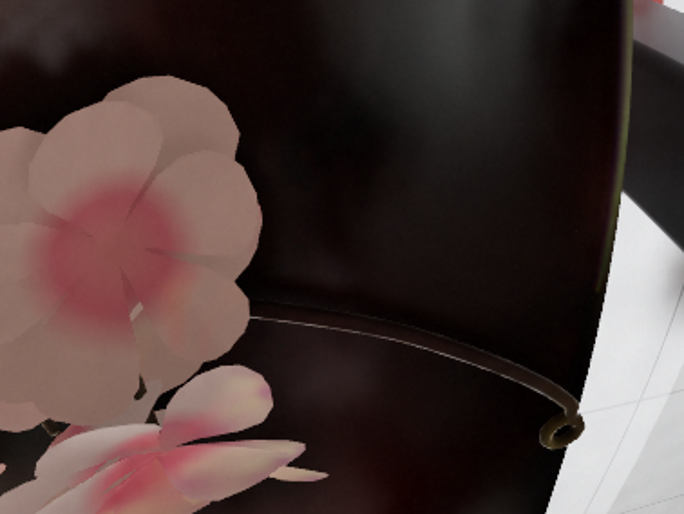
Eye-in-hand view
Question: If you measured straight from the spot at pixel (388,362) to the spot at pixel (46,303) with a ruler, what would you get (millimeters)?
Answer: 60

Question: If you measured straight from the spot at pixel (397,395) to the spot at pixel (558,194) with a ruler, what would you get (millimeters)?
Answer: 46

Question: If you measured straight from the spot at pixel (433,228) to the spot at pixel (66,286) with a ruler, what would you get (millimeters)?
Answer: 53

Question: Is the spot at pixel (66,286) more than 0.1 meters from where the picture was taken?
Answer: no

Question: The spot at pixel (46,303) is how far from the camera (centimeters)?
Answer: 6.1

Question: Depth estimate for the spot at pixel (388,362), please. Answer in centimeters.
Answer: 10.2

